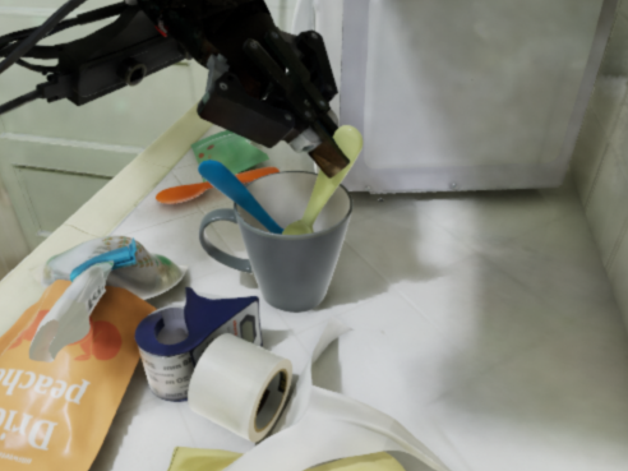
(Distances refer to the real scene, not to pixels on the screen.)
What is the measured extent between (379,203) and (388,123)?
0.105 m

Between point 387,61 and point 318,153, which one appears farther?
point 387,61

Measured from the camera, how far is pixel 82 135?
58.34 inches

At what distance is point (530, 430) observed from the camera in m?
0.382

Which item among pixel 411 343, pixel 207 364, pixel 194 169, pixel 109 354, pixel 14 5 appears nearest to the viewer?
pixel 207 364

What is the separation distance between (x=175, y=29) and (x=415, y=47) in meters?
0.256

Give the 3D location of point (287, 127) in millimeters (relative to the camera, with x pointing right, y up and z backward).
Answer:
(-17, 70, -332)

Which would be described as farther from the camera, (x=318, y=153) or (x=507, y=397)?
(x=507, y=397)

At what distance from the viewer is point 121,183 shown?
62.4cm

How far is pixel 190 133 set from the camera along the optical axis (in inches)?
29.37

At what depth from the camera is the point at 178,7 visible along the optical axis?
32.4 cm

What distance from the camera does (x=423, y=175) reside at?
0.587 m

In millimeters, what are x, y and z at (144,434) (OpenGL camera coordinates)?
(-120, -141, -374)

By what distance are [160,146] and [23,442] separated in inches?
17.35

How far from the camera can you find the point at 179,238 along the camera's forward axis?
55.3 cm

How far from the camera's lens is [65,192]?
5.354 feet

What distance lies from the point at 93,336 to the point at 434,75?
15.41 inches
